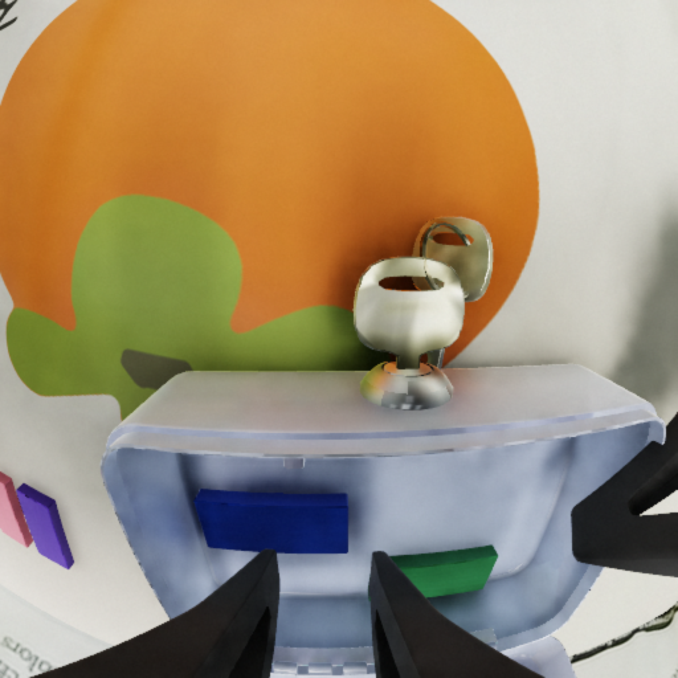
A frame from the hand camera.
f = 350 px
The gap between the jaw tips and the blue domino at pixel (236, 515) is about 1.2 in.
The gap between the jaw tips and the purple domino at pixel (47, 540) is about 5.4 in.
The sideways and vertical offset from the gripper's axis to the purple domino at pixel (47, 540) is 5.1 in to the left and 1.5 in down.
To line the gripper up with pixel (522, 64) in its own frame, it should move 2.3 in to the right and 5.4 in up.
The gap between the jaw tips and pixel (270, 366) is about 2.2 in.
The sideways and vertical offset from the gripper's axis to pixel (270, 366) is 0.6 in to the left and 1.9 in up.
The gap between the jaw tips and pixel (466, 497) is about 2.0 in.
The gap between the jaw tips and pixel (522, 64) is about 5.9 in.
